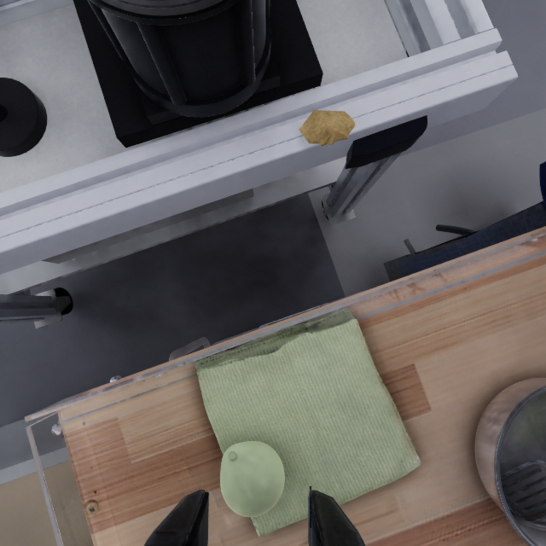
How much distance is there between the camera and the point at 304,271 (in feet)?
2.463

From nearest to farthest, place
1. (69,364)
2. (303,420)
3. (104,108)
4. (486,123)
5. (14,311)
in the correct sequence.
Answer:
(303,420) < (104,108) < (14,311) < (69,364) < (486,123)

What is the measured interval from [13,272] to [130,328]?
0.251 meters

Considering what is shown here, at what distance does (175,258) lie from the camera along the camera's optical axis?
752 mm

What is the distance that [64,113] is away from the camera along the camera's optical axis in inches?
10.60

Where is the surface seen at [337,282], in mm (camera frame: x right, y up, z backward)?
(145, -22, -749)

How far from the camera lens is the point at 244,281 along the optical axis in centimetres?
74.8

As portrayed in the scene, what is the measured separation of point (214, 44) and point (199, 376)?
0.178 meters

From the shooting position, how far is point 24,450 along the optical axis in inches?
12.97

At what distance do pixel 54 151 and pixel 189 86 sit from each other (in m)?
0.155

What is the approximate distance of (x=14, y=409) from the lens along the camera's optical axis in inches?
28.31

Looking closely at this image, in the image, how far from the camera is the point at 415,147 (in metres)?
0.779

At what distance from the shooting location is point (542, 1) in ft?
2.676

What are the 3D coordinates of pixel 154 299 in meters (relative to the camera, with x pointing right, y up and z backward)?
(-0.265, -0.058, -0.743)

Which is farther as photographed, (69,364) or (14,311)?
(69,364)

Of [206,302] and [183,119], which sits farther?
[206,302]

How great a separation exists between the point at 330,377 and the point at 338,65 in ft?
0.811

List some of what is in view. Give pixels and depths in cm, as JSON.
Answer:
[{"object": "light green fruit", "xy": [262, 471], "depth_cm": 16.9}]
